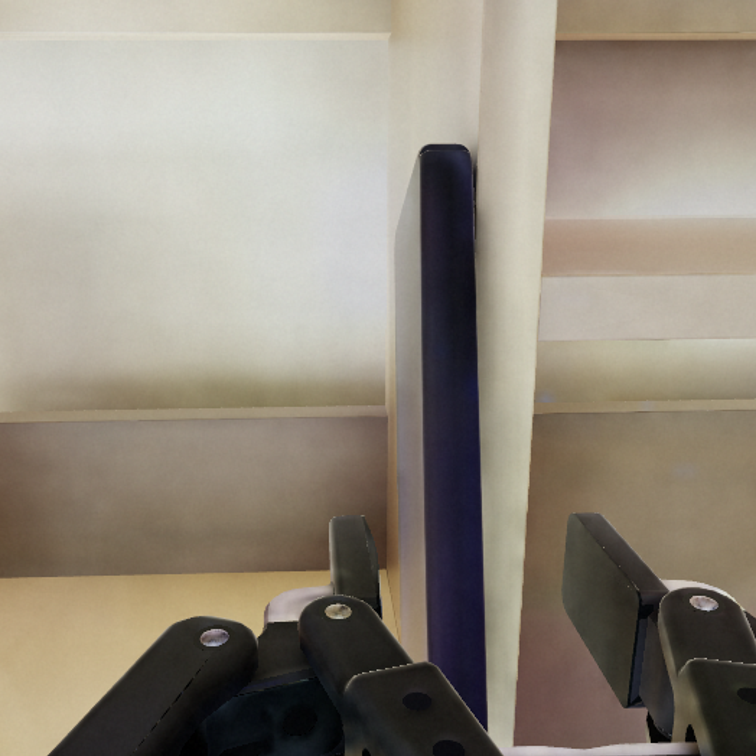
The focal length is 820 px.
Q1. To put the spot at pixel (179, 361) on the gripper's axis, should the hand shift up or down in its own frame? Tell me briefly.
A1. It's down in the gripper's frame.

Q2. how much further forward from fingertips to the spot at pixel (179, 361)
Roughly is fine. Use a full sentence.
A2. Only counting the approach direction, the spot at pixel (179, 361) is forward of the fingertip plane by 32 cm.

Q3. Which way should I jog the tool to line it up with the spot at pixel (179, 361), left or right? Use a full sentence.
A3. For alignment with the spot at pixel (179, 361), the direction of travel is left.

